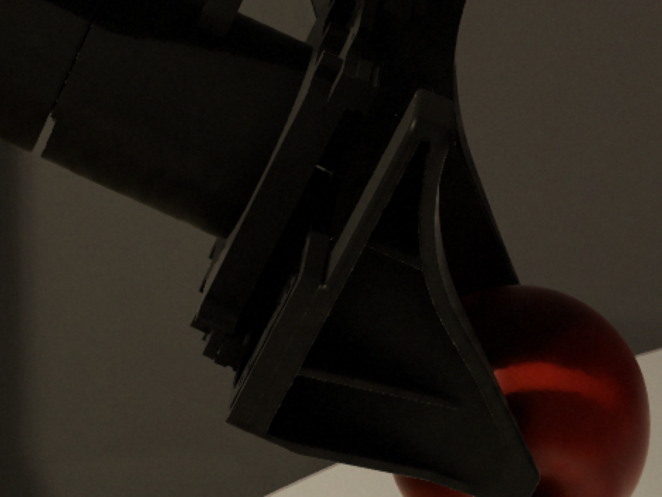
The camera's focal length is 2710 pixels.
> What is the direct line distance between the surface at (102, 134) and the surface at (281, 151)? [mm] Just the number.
48
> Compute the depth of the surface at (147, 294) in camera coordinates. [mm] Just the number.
1823
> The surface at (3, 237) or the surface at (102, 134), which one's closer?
surface at (102, 134)
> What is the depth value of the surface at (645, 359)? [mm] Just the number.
1031
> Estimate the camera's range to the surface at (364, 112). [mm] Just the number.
677
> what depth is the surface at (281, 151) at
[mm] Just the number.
684
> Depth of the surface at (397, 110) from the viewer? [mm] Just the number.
758
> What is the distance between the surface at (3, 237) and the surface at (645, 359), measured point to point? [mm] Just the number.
867
